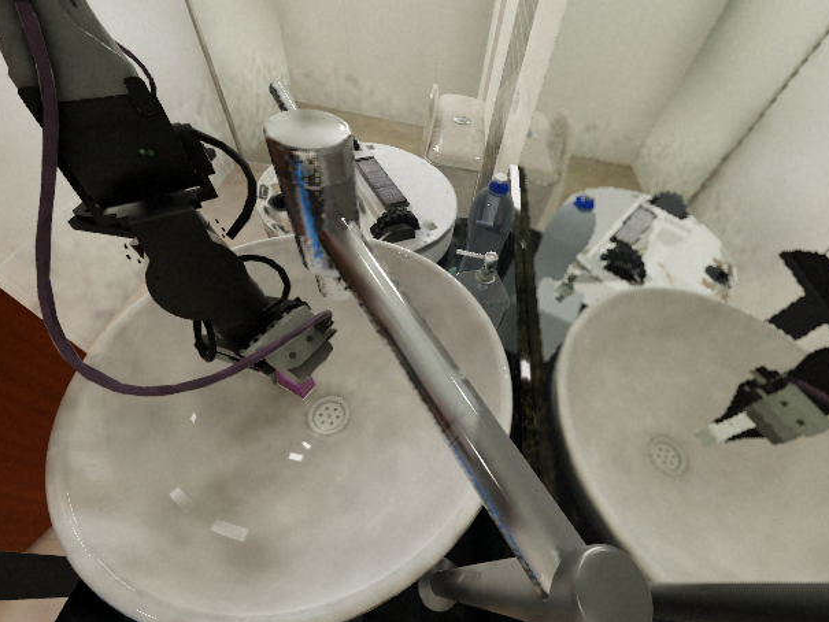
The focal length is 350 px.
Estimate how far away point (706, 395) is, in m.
0.159
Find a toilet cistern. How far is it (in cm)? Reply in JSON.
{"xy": [454, 123], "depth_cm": 107.7}
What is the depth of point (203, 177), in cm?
28.1
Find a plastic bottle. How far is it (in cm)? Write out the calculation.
Pixel: (491, 219)
Edge pixels: (467, 217), (512, 226)
Apparent size = √((512 - 467)² + (226 - 217)²) = 46 px
True size ≈ 6.4 cm
Depth = focal length × true size / apparent size = 350 × 6.4 / 46 = 48.7 cm
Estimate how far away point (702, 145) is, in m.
0.184
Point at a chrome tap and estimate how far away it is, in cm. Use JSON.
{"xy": [540, 588], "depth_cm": 10.6}
